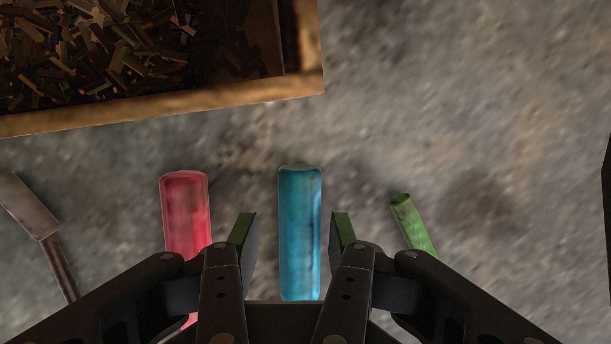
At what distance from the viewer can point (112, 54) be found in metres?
0.146

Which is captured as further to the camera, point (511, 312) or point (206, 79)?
point (206, 79)

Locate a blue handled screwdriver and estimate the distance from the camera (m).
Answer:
(300, 194), 0.165 m

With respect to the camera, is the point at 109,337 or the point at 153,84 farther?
the point at 153,84

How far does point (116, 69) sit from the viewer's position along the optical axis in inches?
5.76

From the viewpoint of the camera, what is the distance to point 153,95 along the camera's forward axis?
90 mm

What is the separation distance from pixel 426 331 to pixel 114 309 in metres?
0.102

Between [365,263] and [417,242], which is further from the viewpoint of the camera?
[417,242]

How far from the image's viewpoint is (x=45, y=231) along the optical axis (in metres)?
0.180

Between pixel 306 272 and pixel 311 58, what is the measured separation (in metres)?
0.121

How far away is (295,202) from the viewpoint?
0.166 metres

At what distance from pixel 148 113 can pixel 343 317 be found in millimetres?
75

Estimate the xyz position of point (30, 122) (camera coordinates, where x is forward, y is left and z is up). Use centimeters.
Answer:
(9.1, 7.6, 1.4)

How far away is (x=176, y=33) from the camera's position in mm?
146

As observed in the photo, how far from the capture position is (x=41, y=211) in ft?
0.597

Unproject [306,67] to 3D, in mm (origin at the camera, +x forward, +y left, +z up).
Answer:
(88, 0, 28)

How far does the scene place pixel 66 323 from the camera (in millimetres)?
88

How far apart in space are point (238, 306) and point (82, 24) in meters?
0.139
